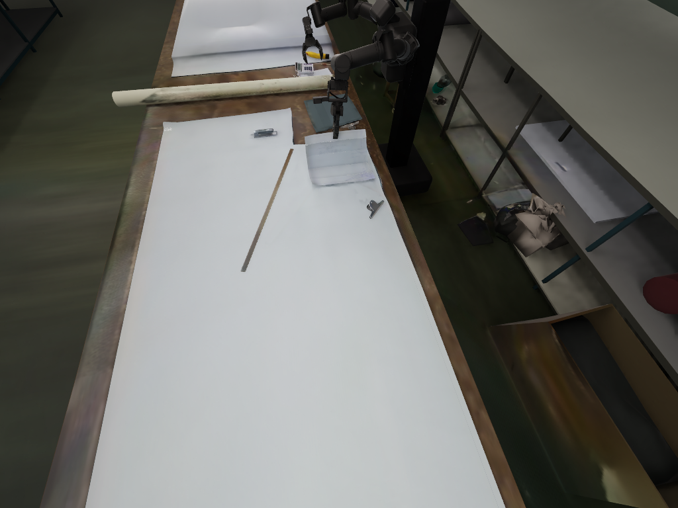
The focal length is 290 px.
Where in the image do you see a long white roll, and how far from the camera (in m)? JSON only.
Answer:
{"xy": [212, 89], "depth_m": 2.090}

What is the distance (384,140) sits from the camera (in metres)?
3.180

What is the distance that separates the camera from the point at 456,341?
1224 millimetres

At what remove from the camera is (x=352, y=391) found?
111.2 cm

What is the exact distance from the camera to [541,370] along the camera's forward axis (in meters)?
1.655

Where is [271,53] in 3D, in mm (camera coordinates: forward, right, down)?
(2513, -597, -1760)

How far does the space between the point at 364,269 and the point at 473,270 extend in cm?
134.3

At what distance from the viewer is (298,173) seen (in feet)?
5.720

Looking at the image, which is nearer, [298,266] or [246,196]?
[298,266]

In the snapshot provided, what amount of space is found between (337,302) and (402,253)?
42.1 centimetres

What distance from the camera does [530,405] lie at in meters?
1.761

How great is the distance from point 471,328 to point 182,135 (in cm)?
241.8

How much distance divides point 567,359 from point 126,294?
2.219 metres

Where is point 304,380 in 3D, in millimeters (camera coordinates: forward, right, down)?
(1133, -135, 500)

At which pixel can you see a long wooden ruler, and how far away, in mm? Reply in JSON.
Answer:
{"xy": [283, 173], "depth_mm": 1739}

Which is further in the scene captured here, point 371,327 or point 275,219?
point 275,219

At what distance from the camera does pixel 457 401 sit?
1098 millimetres

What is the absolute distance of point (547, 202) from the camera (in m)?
1.973

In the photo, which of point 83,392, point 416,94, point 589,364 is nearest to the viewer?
point 83,392
